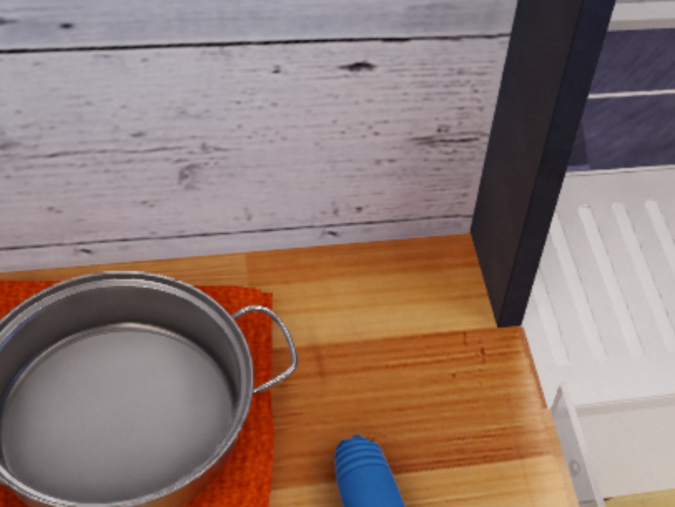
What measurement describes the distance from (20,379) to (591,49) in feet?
0.844

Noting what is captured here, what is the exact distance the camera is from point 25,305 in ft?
1.471

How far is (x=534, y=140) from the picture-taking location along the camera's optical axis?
0.417 metres

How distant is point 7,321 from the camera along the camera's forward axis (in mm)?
444

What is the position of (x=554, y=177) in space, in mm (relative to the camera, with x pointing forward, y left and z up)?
(419, -82, 29)

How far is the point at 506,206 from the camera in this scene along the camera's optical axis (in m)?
0.463

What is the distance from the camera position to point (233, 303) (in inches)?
19.28

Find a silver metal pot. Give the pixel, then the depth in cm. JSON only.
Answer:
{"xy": [102, 396], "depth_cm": 45.6}

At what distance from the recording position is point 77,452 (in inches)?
17.31

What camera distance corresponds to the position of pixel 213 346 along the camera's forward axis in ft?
1.526

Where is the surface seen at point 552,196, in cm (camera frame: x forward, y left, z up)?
(42.8, -8.3, 2.2)

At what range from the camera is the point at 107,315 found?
1.549 feet

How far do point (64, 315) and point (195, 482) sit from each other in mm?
93

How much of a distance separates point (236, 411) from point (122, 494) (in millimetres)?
53

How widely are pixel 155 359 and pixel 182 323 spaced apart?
0.018 metres
